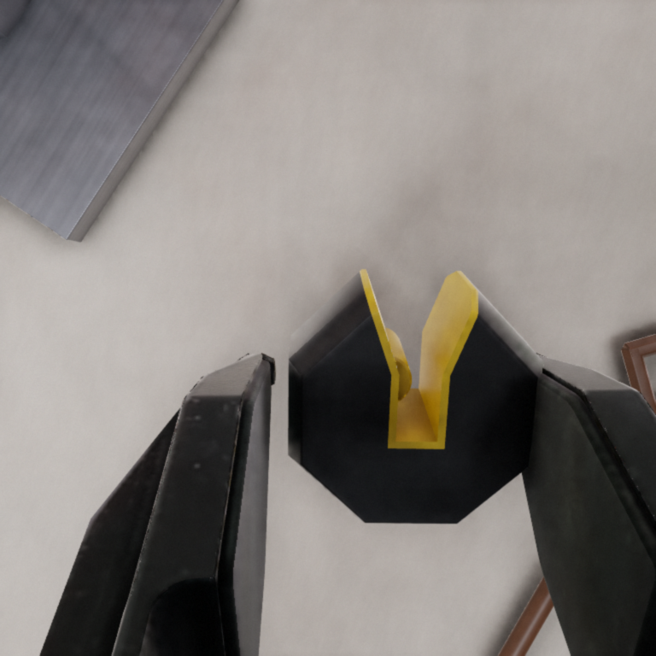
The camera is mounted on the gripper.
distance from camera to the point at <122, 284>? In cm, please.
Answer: Approx. 14.7 centimetres
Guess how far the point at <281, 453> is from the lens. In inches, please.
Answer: Approx. 5.8 inches
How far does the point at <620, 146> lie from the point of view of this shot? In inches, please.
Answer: Approx. 5.7 inches
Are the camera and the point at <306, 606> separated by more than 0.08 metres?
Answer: Yep
